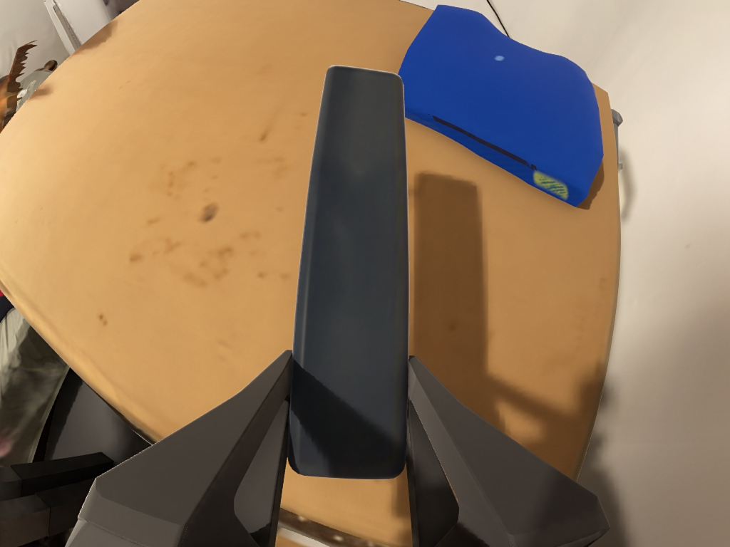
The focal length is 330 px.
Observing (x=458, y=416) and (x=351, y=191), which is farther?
(x=351, y=191)

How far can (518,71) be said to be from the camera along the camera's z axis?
216 millimetres

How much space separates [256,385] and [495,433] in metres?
0.056

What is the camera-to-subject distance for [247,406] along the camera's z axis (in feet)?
0.212

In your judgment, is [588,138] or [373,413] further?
[588,138]

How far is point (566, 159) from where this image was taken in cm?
19.9

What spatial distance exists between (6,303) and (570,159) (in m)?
1.128

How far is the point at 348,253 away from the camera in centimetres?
10.6

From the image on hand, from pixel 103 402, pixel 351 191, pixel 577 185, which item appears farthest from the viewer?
pixel 103 402

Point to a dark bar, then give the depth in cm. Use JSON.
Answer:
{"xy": [359, 329], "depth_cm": 9.9}

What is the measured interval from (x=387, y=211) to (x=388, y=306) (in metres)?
0.033

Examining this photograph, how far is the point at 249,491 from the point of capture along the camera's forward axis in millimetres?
75

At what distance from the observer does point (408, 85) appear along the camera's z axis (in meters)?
0.225

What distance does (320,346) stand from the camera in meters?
0.097

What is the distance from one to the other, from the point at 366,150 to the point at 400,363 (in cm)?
7.6

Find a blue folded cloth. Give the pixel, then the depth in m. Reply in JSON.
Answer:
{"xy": [521, 102], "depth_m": 0.208}

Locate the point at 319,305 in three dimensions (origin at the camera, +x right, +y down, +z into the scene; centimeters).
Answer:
(-1.4, 1.0, 10.1)

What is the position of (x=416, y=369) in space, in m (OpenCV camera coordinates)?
(0.015, 0.028, 0.092)

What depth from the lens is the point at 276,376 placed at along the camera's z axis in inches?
3.22
